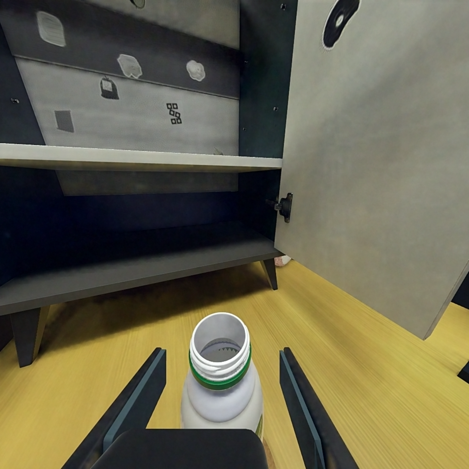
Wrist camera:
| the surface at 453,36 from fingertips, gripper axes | Right by 18.4 centimeters; up by 24.1 centimeters; forward by 2.8 centimeters. |
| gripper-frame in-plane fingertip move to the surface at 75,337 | Left by 30.8 centimeters; down by 12.2 centimeters. |
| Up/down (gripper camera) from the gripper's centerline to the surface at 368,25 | Up. |
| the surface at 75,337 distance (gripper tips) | 39.4 centimeters. |
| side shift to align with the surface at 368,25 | Right by 15.5 centimeters. |
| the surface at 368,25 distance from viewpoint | 17.2 centimeters. |
